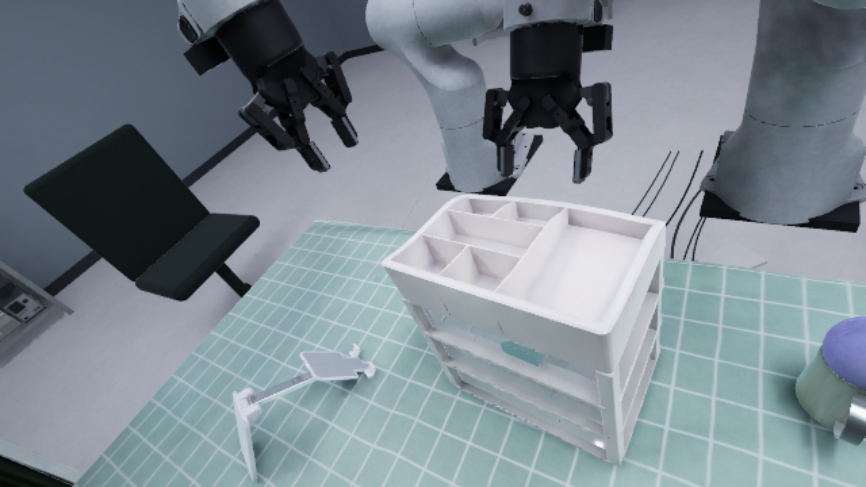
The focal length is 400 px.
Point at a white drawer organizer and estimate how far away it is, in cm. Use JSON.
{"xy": [525, 328], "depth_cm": 31.9}
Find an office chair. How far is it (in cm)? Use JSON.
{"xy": [110, 209], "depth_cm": 151.3}
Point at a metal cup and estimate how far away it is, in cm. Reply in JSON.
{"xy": [822, 397], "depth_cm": 37.3}
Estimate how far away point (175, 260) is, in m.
1.610
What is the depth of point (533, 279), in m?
0.379
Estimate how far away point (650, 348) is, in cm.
42.4
